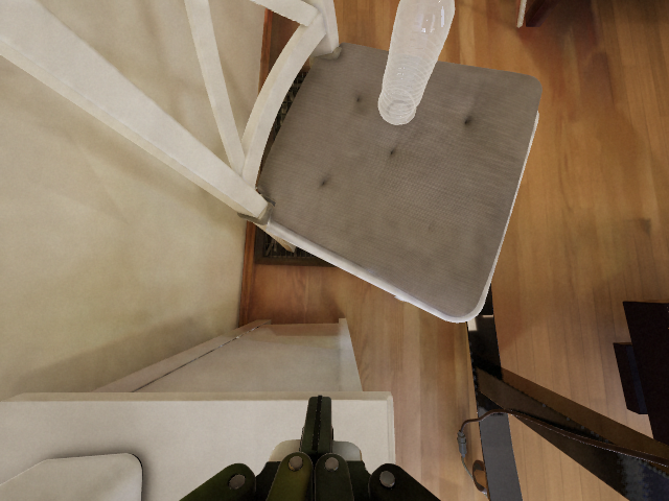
Need depth of the point at column 603, row 359 from the camera. (in millimeters) Tell me briefly. It's roughly 802 millimeters from the lens.
From this vantage point, how far off is the bottle at column 421, row 23, in millimeters? Tell me briefly. Roughly 252 millimeters from the viewpoint.
Can you tell how far the white chair at column 32, row 36 is from the camera, in millimeters? Tell me briefly. Looks like 139 millimeters.
